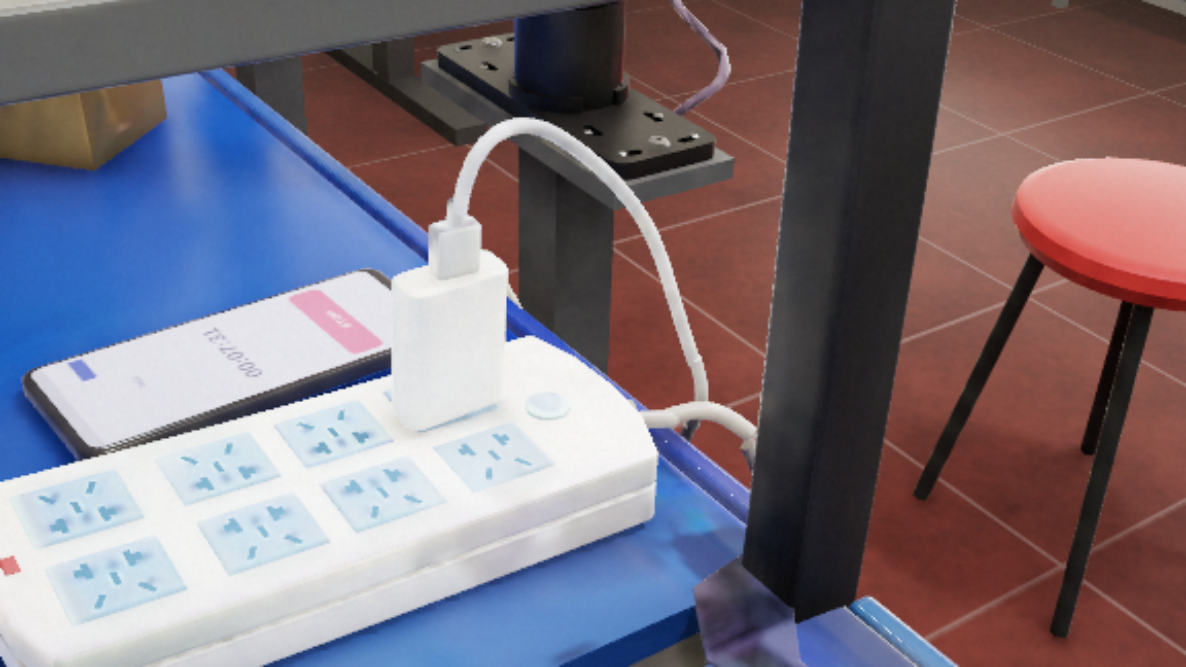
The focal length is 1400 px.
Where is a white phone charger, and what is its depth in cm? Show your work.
Position in the image: (431, 363)
Edge pixels: (391, 313), (506, 313)
Span in the image = 506 - 391 = 115 px
Physical span ~ 4.1 cm
Distance from the camera = focal length * physical span / span in the image = 1400 * 4.1 / 115 = 49.9 cm
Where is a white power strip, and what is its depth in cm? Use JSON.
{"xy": [311, 501], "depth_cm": 47.4}
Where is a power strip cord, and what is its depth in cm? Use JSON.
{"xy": [740, 429], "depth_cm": 56.9}
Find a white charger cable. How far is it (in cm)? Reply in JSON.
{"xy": [501, 134], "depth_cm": 47.6}
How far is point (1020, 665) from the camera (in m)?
1.592
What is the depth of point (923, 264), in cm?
241.5
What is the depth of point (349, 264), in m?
0.686
